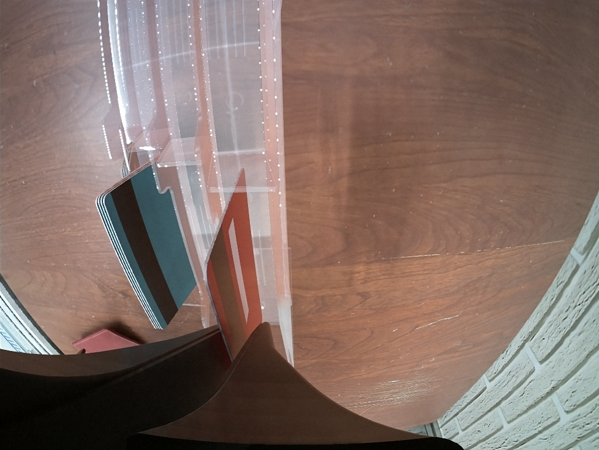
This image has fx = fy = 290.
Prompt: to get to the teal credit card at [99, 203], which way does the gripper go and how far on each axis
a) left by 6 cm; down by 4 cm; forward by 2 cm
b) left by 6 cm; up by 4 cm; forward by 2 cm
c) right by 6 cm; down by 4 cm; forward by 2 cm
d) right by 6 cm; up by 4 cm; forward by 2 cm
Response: b) left by 6 cm; up by 4 cm; forward by 2 cm

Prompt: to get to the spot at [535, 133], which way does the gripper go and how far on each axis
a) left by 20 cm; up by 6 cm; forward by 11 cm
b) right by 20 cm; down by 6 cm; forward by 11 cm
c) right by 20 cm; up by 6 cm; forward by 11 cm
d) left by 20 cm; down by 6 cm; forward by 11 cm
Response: c) right by 20 cm; up by 6 cm; forward by 11 cm

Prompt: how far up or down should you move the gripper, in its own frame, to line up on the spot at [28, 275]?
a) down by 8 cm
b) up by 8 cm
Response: a) down by 8 cm

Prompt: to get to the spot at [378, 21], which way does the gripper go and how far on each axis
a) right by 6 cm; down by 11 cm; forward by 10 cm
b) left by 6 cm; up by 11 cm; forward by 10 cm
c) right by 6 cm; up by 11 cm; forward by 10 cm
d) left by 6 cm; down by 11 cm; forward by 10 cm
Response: c) right by 6 cm; up by 11 cm; forward by 10 cm

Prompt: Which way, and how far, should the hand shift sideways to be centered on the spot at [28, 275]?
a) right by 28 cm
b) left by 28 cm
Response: b) left by 28 cm

